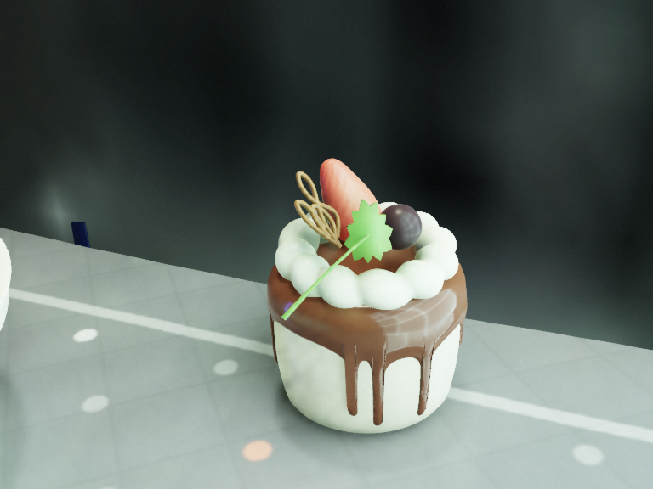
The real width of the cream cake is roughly 63 millimeters.
